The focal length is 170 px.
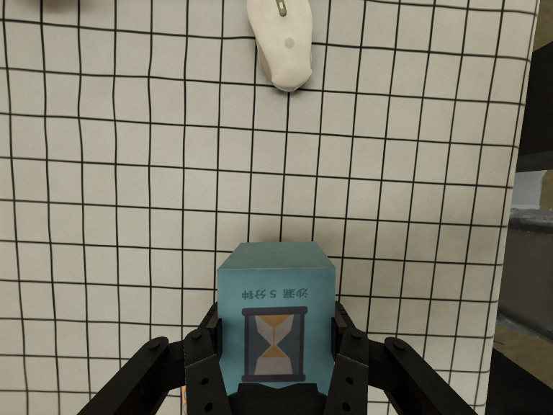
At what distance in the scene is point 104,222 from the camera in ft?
0.66

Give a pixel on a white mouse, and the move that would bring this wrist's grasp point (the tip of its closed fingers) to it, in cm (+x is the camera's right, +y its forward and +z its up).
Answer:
(285, 21), offset (0.8, 2.1, 24.3)

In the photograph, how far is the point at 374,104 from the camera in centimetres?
19.6

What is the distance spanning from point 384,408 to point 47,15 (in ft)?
1.99

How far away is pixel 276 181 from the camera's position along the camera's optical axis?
0.20m

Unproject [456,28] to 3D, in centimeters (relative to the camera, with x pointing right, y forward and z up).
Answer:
(19.9, 19.0, 19.7)

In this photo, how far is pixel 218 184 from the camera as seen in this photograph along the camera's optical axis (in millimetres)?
200

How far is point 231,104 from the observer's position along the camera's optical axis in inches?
7.56

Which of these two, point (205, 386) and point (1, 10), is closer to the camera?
point (205, 386)

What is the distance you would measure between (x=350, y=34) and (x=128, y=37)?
0.24 meters

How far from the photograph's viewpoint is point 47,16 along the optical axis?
18.3cm

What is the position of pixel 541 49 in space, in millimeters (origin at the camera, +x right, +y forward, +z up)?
(348, 227, 207)

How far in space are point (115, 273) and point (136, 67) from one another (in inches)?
9.25

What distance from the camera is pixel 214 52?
0.618 feet

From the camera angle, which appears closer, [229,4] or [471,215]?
[229,4]

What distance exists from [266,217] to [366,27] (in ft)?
0.77

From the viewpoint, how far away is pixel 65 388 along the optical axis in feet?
0.71
